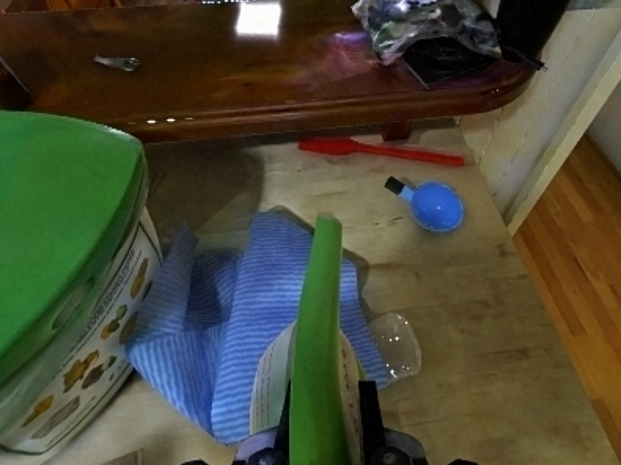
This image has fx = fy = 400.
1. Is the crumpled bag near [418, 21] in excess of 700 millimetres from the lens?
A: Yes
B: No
B: No
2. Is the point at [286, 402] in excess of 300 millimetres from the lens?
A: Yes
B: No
B: No
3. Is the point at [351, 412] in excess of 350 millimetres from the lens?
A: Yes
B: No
B: No
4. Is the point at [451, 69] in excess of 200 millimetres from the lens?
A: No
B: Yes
B: Yes
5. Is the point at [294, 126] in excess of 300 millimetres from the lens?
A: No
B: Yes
B: Yes
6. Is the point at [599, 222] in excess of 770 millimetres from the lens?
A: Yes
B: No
A: Yes
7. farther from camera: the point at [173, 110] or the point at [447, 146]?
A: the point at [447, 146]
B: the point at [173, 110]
A: the point at [447, 146]
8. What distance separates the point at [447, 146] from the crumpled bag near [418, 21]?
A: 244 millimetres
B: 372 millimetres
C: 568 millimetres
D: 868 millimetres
A: 244 millimetres
